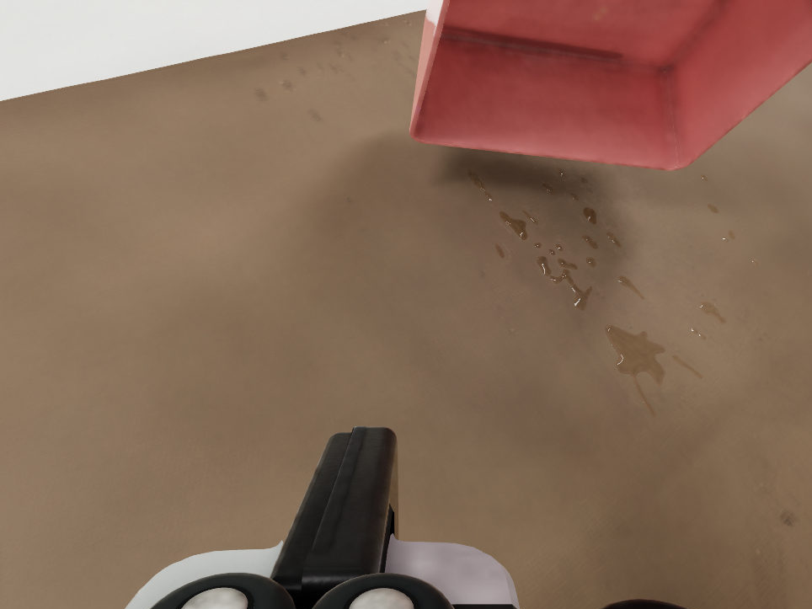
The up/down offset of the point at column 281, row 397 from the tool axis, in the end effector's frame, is 7.8 cm down.
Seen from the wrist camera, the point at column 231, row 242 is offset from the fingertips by 14.2 cm left.
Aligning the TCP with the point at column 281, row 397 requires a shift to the left.
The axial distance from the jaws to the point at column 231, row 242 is 34.9 cm.
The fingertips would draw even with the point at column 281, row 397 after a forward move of 28.2 cm.
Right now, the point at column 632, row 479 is 37.2 cm from the gripper tips.
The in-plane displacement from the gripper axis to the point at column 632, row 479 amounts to 15.8 cm right and 14.8 cm down.
